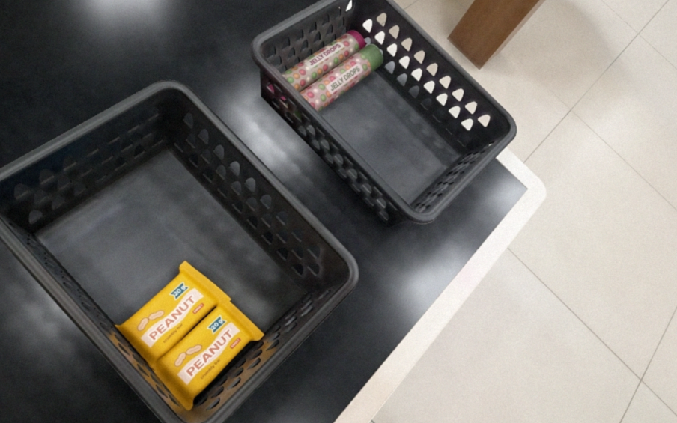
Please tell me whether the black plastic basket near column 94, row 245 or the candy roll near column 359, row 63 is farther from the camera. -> The candy roll
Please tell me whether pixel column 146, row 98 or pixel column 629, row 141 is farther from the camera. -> Pixel column 629, row 141
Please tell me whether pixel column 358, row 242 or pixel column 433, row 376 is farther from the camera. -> Pixel column 433, row 376
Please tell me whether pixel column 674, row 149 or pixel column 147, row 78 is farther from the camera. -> Pixel column 674, row 149
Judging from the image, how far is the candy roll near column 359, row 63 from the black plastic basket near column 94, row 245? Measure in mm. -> 277 mm
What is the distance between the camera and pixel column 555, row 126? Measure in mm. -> 1779 mm
